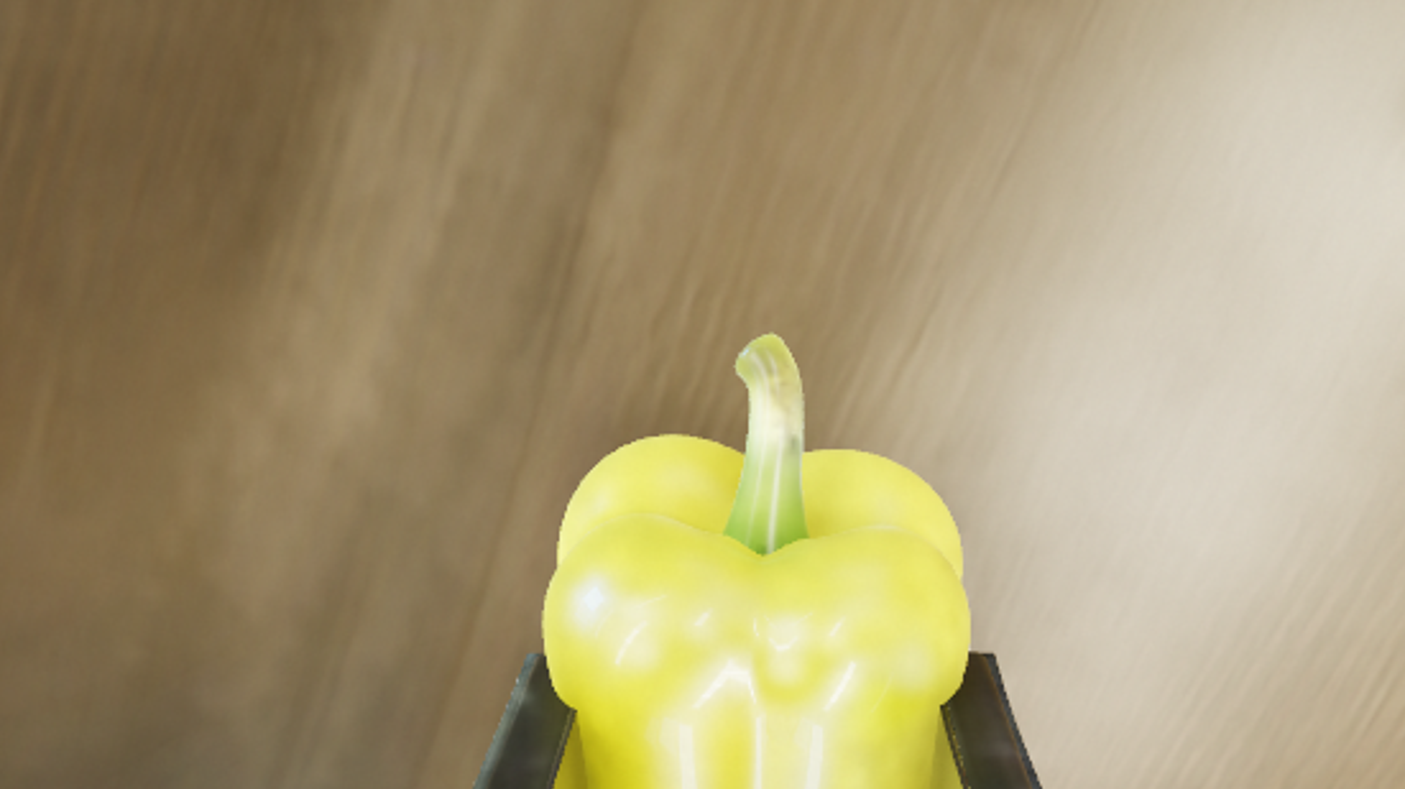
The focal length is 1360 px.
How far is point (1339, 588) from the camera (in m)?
0.213
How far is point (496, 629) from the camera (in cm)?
21.8
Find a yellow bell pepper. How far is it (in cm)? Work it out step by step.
Position in the image: (782, 723)
Endpoints: (546, 657), (963, 681)
Size in the image = sqrt((963 - 546)**2 + (681 - 657)**2) = 418 px
Actual size ~ 4.1 cm
Distance from the camera = focal length * actual size / size in the image = 1360 * 4.1 / 418 = 13.3 cm
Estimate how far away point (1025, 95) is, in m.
0.192
